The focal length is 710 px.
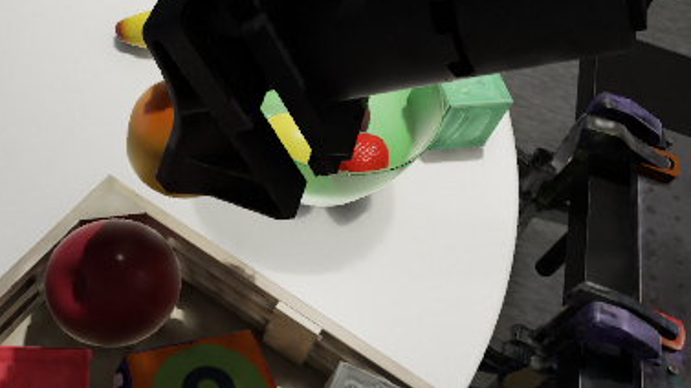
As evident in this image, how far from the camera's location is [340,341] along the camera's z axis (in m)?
0.42

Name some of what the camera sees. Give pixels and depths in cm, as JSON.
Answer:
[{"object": "red toy apple", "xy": [87, 301], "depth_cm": 37.3}]

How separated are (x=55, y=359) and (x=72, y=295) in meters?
0.07

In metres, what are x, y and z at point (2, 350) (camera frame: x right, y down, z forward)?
(-0.156, 0.071, 0.307)

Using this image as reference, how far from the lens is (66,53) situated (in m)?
0.56

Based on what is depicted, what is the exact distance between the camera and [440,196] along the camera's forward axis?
22.61 inches

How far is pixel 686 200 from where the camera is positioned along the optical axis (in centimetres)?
72.6

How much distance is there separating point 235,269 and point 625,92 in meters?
0.56

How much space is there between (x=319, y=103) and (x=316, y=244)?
0.848ft

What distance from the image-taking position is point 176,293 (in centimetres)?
41.1

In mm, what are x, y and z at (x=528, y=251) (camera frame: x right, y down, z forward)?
(484, 157, 1964)

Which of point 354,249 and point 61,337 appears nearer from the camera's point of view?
point 61,337

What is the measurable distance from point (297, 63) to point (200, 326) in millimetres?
249

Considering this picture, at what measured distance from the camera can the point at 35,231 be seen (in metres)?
0.47

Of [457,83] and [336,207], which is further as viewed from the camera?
[457,83]

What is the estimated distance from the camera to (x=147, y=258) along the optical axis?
38.8 centimetres

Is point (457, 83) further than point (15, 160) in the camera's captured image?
Yes

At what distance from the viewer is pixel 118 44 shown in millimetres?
582
